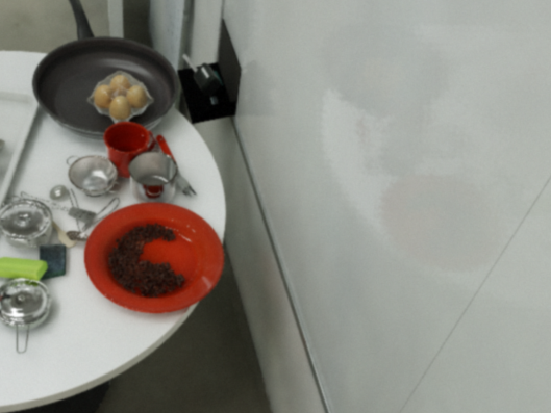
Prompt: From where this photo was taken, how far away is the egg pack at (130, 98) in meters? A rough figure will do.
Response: ~1.6 m

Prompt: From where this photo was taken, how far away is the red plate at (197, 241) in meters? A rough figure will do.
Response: ~1.4 m

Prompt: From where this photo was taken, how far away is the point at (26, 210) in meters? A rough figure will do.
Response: ~1.4 m

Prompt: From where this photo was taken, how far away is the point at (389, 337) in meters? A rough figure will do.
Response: ~1.1 m

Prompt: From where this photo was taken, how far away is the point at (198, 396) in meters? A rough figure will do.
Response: ~2.0 m

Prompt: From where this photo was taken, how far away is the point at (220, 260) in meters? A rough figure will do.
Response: ~1.4 m

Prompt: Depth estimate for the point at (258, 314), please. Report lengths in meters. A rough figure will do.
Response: ~1.9 m

